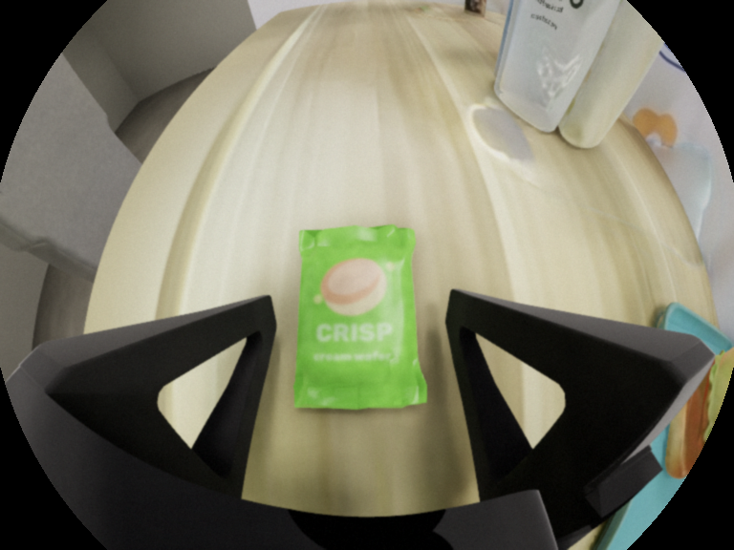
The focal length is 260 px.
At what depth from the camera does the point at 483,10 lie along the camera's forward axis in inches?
10.48

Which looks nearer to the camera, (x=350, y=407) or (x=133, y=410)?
(x=133, y=410)

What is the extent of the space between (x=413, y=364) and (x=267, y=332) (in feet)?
0.172

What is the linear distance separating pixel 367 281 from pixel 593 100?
0.195m

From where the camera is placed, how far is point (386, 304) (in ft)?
0.305

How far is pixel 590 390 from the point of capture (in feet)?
0.081

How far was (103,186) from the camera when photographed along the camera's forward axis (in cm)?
18.8

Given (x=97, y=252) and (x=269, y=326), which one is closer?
(x=269, y=326)

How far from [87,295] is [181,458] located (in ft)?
6.449

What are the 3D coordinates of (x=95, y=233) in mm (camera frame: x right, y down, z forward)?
(-322, -49, 185)

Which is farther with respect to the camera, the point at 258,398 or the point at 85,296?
the point at 85,296

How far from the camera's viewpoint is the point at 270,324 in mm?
88

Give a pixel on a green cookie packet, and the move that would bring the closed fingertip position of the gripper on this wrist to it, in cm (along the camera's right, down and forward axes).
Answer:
[370,264], offset (0.4, -1.6, 0.8)

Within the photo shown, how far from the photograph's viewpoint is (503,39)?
0.131 m

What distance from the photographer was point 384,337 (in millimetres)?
89

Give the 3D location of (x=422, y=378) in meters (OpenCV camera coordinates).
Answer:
(0.020, 0.037, 0.086)

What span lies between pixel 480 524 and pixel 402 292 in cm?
8.7

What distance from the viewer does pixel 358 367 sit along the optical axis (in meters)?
0.086
